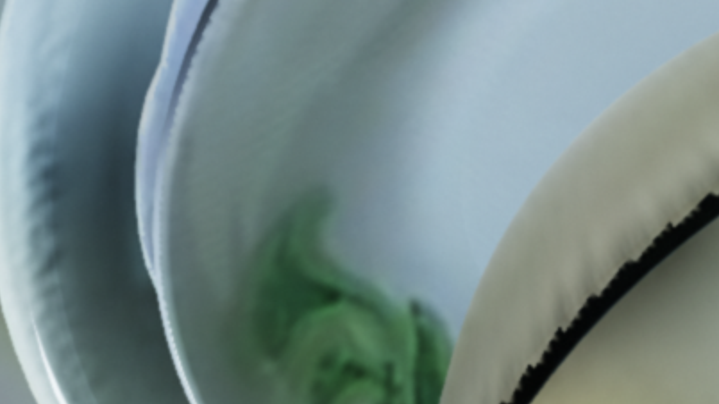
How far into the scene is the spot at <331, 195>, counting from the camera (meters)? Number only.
0.170

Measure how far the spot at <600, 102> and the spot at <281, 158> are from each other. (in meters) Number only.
0.050

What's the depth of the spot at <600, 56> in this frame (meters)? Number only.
0.172

